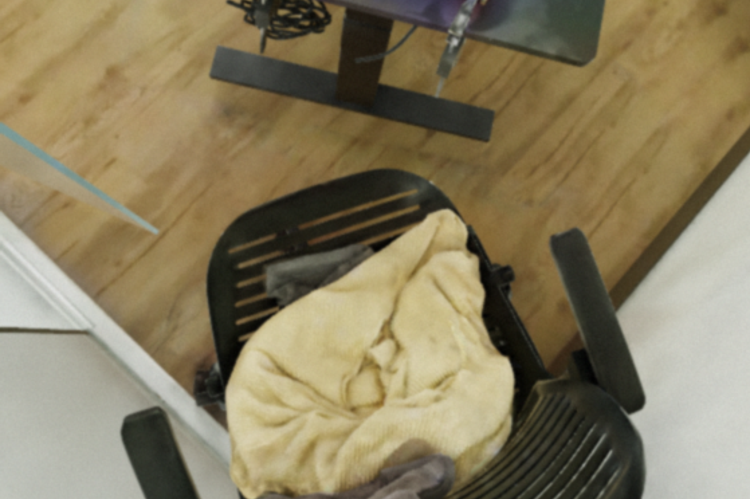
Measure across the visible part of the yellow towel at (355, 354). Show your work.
Actual size ≈ 38.1 cm
Endpoints: (237, 359), (496, 349)
Apparent size = sqrt((496 - 237)^2 + (359 - 349)^2) = 259 px
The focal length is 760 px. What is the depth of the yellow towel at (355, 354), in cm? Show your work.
Depth = focal length * actual size / apparent size = 760 * 38.1 / 259 = 111.8 cm
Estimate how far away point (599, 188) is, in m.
1.752
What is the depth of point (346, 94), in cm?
157.1
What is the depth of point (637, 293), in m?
1.563
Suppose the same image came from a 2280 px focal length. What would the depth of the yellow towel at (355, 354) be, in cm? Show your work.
Depth = focal length * actual size / apparent size = 2280 * 38.1 / 259 = 335.4 cm
